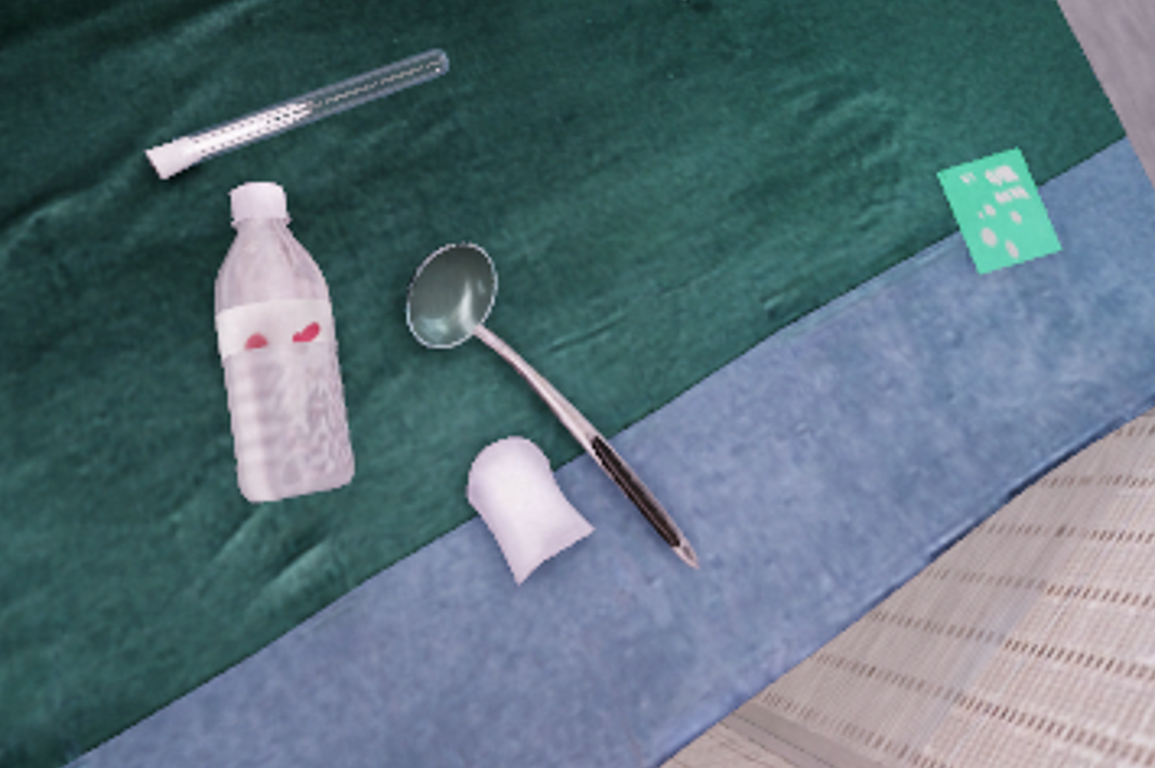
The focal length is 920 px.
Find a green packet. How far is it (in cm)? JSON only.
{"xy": [1000, 232], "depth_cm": 81.8}
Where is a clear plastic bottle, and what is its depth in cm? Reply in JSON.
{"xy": [287, 427], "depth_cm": 53.7}
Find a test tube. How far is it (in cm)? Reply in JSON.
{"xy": [310, 105], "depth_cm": 62.1}
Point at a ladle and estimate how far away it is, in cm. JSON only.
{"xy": [440, 291], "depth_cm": 63.5}
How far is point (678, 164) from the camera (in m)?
0.729
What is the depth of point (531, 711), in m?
0.620
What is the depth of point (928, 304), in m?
0.787
